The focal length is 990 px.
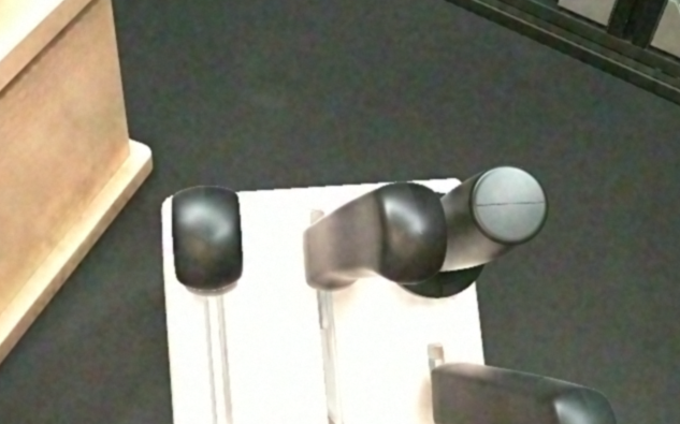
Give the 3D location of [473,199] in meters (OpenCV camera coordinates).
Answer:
(0.023, -0.002, 0.171)

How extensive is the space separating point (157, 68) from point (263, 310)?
261mm

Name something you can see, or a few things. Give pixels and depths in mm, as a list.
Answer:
- black handled utensil [480,404]: 194 mm
- knife [410,213]: 169 mm

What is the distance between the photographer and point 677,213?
0.419m

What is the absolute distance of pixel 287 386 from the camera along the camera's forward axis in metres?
0.215

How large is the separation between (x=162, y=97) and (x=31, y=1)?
141mm

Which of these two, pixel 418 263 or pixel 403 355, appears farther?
pixel 403 355

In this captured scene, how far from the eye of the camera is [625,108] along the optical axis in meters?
0.461

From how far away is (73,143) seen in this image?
1.159 feet

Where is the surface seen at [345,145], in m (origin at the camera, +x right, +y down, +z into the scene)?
(0.002, -0.029, 0.430)

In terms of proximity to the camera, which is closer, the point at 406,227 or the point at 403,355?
the point at 406,227

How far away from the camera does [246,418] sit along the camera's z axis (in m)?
0.213

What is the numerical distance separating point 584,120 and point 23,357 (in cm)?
26.5

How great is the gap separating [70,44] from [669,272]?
245mm

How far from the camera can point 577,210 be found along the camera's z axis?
41.5 centimetres

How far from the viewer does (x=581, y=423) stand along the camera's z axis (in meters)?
0.168

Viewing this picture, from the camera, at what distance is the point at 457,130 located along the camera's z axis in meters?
0.442

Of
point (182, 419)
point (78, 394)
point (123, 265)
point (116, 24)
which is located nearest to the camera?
point (182, 419)
